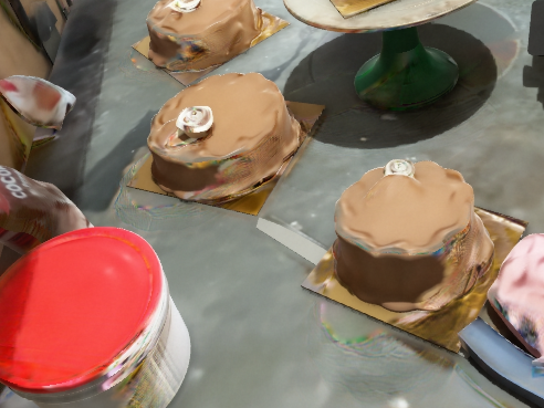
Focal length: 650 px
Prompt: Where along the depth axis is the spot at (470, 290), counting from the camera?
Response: 63.6 cm

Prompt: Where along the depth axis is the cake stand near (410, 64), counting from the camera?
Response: 84.8 cm

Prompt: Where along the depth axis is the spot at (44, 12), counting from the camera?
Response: 120.7 cm

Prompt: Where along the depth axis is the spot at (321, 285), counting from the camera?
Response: 68.2 cm

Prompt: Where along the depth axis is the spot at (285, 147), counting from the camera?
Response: 83.0 cm

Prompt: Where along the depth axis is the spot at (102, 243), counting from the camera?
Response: 63.9 cm

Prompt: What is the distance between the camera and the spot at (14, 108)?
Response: 97.6 cm

